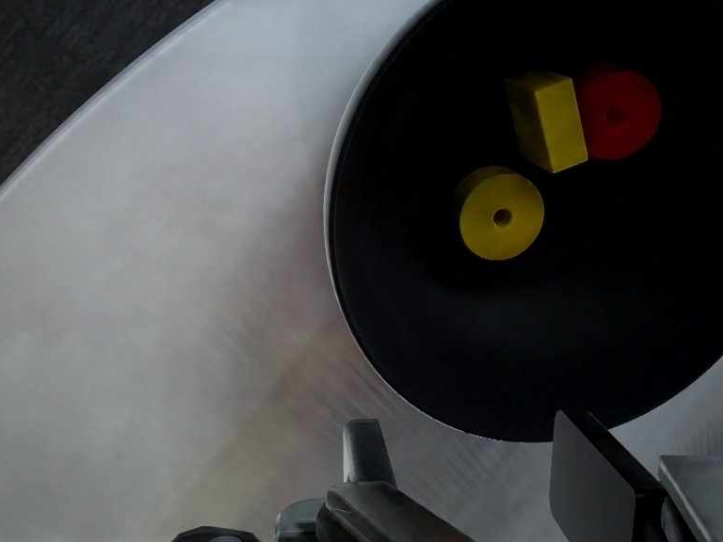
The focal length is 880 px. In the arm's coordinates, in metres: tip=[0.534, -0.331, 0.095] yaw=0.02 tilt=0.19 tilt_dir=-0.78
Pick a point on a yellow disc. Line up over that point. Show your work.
Yellow disc: at (518, 231)
Going straight down, the gripper lands at: (333, 253)
Offset right in the image ≈ 0.081 m
Offset up in the image ≈ -0.006 m, ignoring height (the point only appears above the landing spot because of the viewpoint)
Image right, in the arm's axes = (cos(yaw), sin(yaw)) = (cos(0.02), sin(0.02)) = (1.000, 0.020)
Image up, in the arm's axes = (-sin(yaw), cos(yaw)) = (-0.020, 1.000)
Move = offset right × image right + offset up × image up = 0.081 × (1.000, 0.020) + (-0.006) × (-0.020, 1.000) = (0.081, -0.004) m
New position = tip + move = (0.534, -0.331) + (0.081, -0.004) = (0.615, -0.335) m
Distance to move = √(0.081² + (-0.004)²) = 0.081 m
Lined up to begin with (within 0.02 m)? 0.081 ≥ 0.02, so no
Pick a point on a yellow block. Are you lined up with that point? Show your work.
Yellow block: at (549, 139)
Going straight down, the gripper lands at: (333, 253)
Offset right in the image ≈ 0.083 m
Offset up in the image ≈ 0.033 m
Image right, in the arm's axes = (cos(yaw), sin(yaw)) = (cos(0.02), sin(0.02)) = (1.000, 0.020)
Image up, in the arm's axes = (-sin(yaw), cos(yaw)) = (-0.020, 1.000)
Move = offset right × image right + offset up × image up = 0.083 × (1.000, 0.020) + 0.033 × (-0.020, 1.000) = (0.082, 0.035) m
New position = tip + move = (0.534, -0.331) + (0.082, 0.035) = (0.616, -0.296) m
Distance to move = √(0.082² + 0.035²) = 0.089 m
Lined up (within 0.02 m)? 0.089 ≥ 0.02, so no
